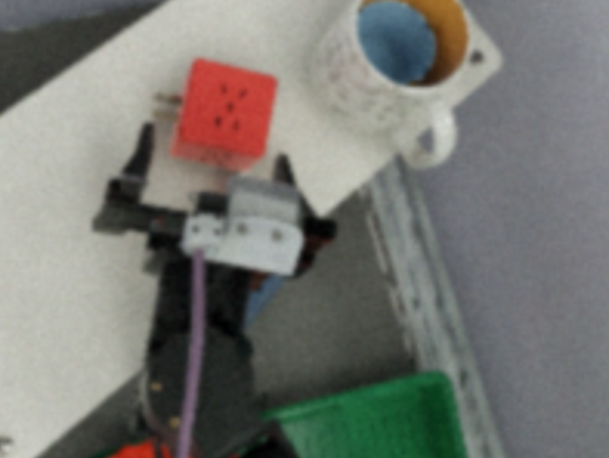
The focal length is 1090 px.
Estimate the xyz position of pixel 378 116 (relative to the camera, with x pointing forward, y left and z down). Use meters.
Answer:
(0.801, -0.055, -0.083)

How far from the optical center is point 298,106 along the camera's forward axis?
0.843 metres

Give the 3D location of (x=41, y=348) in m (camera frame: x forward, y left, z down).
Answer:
(0.774, 0.176, 0.080)

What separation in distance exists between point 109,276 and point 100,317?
29mm

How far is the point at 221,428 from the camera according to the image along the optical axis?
589mm

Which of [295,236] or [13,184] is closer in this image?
[295,236]

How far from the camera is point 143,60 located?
82.0cm

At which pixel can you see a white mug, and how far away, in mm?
[347,94], 788 mm

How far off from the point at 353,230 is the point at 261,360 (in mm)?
173

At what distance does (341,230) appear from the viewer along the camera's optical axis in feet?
3.954

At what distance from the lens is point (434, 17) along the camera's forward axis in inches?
31.24

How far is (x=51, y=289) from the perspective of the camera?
30.73 inches

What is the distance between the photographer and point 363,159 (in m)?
0.849

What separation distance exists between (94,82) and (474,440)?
0.652 metres

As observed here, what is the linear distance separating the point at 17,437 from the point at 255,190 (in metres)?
0.273

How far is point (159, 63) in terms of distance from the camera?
2.699 feet
